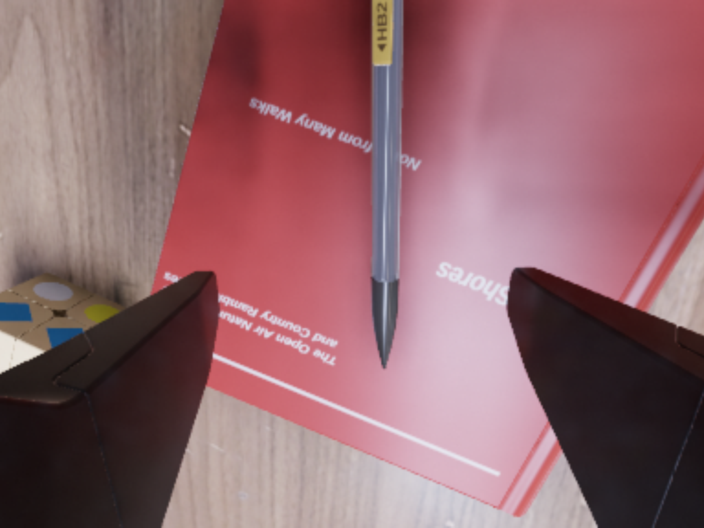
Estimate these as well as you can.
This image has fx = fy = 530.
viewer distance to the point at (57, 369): 6.5 centimeters
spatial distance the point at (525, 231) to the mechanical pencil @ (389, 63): 6.3 centimeters
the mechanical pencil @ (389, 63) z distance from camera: 14.2 centimeters
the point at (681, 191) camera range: 15.3 centimeters
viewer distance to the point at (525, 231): 16.2 centimeters
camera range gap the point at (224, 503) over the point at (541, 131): 10.0 centimeters
